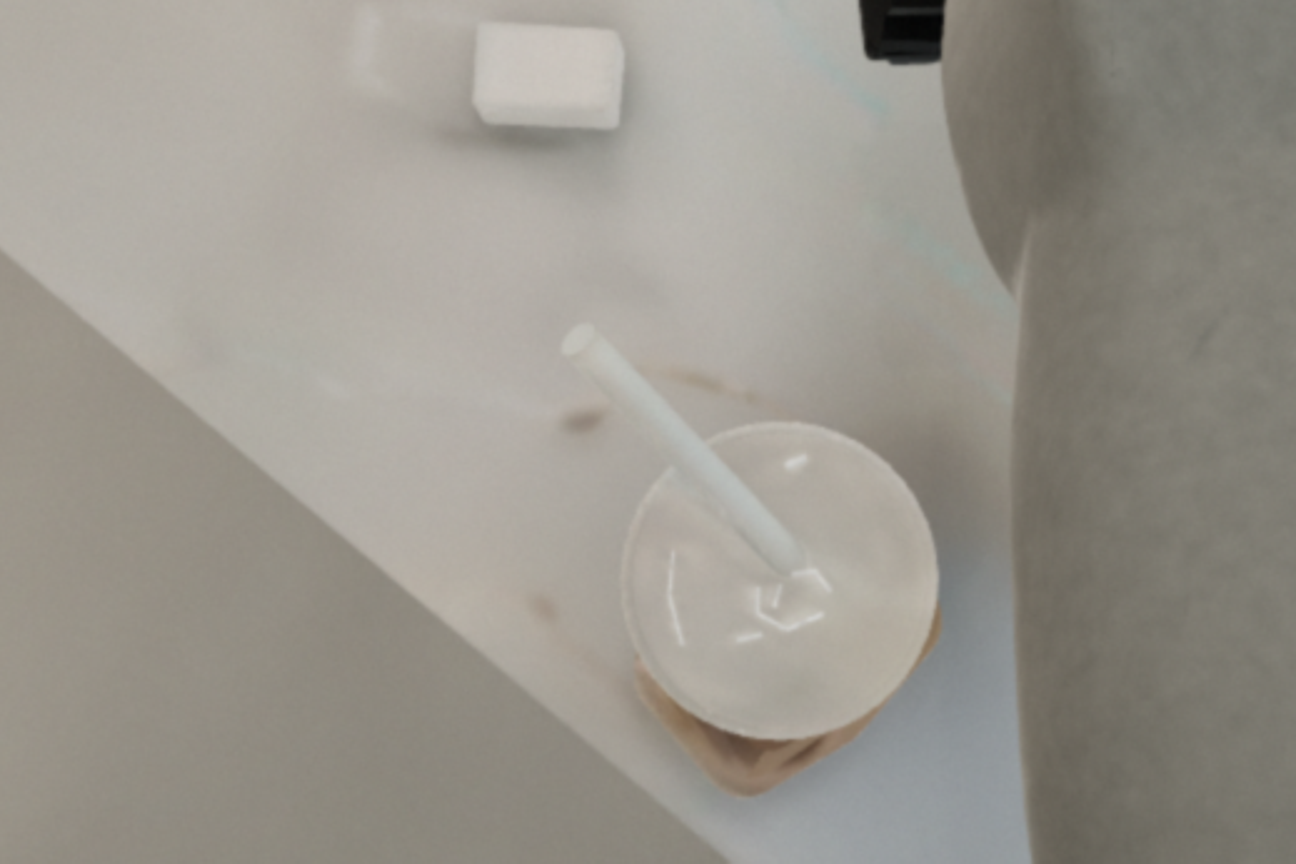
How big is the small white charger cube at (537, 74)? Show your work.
True size ≈ 5.5 cm
Opposite edges: (474, 71), (621, 80)
Size in pixels = √((621 − 474)² + (80 − 71)²) = 147 px
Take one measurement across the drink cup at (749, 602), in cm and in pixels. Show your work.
True size ≈ 8.8 cm
Opposite edges: (661, 667), (897, 494)
Size in pixels = √((897 − 661)² + (667 − 494)²) = 293 px
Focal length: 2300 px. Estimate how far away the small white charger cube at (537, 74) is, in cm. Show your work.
Depth = focal length × true size / size in pixels = 2300 × 5.5 / 147 = 86.1 cm
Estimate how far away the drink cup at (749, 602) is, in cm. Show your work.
Depth = focal length × true size / size in pixels = 2300 × 8.8 / 293 = 69.1 cm
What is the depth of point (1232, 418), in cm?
38.5
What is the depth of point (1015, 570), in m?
0.419
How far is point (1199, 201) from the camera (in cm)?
40.9
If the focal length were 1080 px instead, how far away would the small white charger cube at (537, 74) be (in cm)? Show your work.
Depth = focal length × true size / size in pixels = 1080 × 5.5 / 147 = 40.4 cm
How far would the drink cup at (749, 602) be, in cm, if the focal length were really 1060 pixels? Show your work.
Depth = focal length × true size / size in pixels = 1060 × 8.8 / 293 = 31.8 cm
